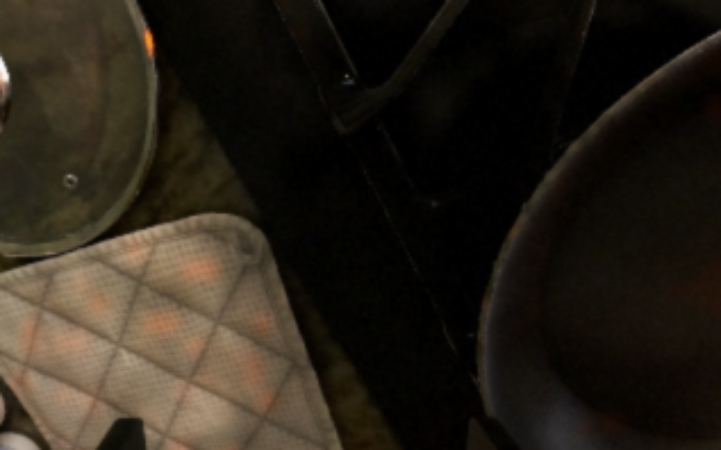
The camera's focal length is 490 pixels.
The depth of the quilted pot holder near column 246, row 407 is 0.292 m.
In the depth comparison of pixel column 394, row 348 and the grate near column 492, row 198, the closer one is the grate near column 492, row 198.
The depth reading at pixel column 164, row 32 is 0.231 m.
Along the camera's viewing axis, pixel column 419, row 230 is 0.233 m out.
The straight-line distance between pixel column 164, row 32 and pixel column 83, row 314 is 0.169 m.
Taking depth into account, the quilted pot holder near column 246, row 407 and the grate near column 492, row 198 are 0.190 m apart.
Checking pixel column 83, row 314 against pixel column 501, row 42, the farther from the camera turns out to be pixel column 83, row 314.
